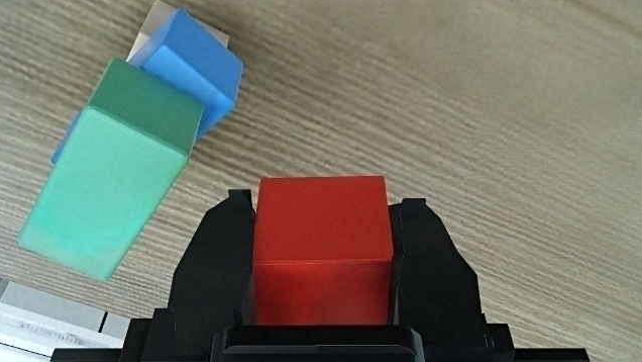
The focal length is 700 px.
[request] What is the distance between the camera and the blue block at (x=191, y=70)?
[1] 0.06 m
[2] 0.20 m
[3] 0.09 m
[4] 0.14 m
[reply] [2] 0.20 m
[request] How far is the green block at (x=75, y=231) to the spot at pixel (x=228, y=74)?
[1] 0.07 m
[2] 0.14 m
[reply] [1] 0.07 m
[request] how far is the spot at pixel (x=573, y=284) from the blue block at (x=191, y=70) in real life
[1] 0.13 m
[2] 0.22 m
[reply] [2] 0.22 m
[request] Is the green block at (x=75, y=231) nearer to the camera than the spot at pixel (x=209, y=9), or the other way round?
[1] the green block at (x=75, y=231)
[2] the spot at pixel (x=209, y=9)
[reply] [1] the green block at (x=75, y=231)
